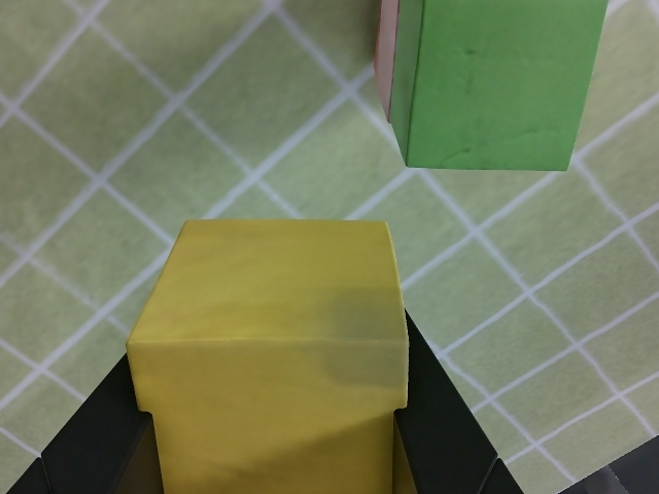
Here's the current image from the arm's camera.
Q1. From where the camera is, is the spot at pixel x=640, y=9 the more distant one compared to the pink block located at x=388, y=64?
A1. yes

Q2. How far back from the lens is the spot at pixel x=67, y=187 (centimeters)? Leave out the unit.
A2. 23.1

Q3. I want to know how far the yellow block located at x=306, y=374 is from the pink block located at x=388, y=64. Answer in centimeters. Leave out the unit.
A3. 10.3

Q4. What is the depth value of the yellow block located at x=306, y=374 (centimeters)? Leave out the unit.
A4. 7.3

